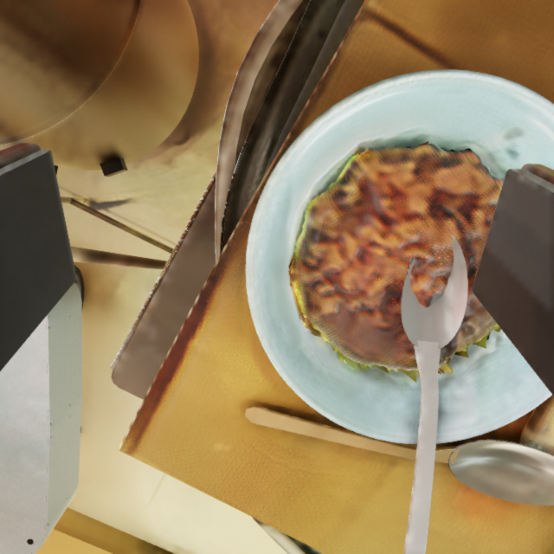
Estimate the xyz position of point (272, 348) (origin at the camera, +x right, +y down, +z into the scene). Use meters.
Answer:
(-0.002, 0.034, 0.211)

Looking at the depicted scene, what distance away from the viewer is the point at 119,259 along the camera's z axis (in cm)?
43.7

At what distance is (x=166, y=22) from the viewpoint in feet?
1.992

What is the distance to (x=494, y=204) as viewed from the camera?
0.227 m

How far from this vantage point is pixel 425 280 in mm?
230

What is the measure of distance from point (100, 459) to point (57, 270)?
4.224ft

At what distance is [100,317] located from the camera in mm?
1121

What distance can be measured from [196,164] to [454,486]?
3.039ft

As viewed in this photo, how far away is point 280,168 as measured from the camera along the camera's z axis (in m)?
0.196

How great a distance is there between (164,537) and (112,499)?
181 mm

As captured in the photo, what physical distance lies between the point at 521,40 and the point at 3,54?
384 mm

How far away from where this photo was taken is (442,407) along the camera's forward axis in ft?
0.752

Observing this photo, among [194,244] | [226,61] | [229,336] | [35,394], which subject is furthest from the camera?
[226,61]

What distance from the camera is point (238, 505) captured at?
286 millimetres

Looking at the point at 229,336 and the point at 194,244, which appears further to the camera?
the point at 194,244

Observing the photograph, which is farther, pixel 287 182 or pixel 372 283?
pixel 372 283

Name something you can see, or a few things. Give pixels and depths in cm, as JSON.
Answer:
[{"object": "spoon", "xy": [418, 327], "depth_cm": 23.3}]

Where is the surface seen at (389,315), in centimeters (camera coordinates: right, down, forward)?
(6.1, 2.1, 23.8)
